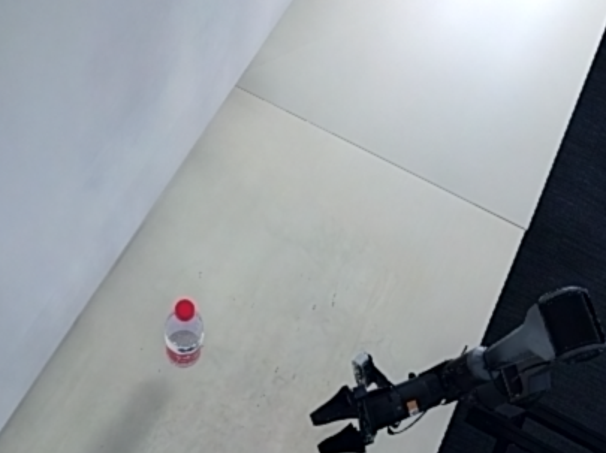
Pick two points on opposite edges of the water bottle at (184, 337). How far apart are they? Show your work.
Real size ≈ 6.0 cm
Opposite edges: (164, 337), (201, 337)
Size in pixels = 201 - 164 = 37 px
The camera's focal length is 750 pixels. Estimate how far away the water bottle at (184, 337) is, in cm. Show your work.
Depth = focal length * real size / size in pixels = 750 * 6.0 / 37 = 121.6 cm
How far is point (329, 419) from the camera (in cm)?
112.7
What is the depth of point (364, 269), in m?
1.499
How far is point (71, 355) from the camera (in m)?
1.321
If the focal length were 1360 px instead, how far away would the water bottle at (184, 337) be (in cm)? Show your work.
Depth = focal length * real size / size in pixels = 1360 * 6.0 / 37 = 220.5 cm
